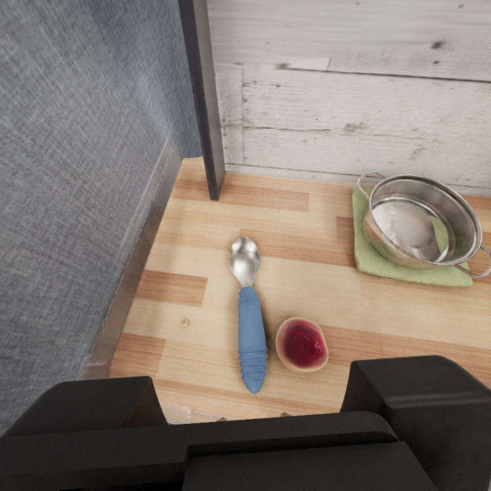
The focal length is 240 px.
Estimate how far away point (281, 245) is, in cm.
25.0
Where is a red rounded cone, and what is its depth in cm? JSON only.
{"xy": [300, 339], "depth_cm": 17.0}
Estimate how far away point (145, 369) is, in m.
0.198
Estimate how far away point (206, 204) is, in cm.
27.5
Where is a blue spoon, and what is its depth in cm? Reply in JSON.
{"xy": [250, 307], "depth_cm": 20.4}
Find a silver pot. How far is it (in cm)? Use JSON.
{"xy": [408, 231], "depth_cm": 24.5}
